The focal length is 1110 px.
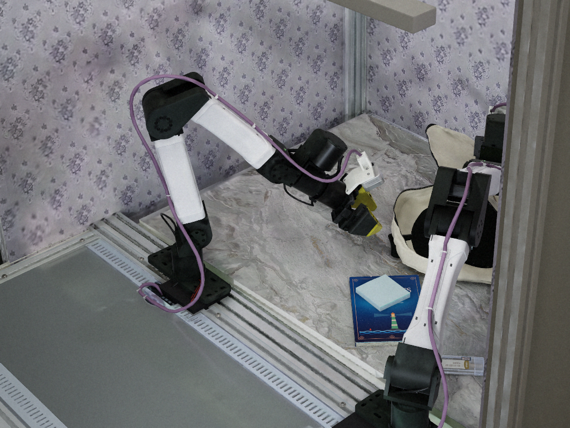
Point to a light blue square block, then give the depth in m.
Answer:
(381,289), 2.171 m

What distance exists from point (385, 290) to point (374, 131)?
676 millimetres

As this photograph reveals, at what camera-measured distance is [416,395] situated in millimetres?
1809

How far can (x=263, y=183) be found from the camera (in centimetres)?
255.9

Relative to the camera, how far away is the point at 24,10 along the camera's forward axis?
2113 mm

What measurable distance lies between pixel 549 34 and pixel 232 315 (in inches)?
49.26

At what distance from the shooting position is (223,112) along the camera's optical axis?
2.036 m

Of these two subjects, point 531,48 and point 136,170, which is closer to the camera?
point 531,48

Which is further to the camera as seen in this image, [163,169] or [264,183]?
[264,183]

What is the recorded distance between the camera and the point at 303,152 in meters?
2.141

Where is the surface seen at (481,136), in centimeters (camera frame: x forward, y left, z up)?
(224.1, -39.6, 15.6)

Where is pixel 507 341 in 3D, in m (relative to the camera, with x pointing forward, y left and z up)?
(1.223, -0.245, -0.140)

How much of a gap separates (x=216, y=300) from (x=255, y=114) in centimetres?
61.3

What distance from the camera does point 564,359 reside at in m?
1.383

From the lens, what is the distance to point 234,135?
6.777ft

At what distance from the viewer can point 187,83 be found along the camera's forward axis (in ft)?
6.747

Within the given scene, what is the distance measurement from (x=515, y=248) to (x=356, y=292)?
1039 mm

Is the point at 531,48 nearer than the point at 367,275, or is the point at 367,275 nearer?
the point at 531,48
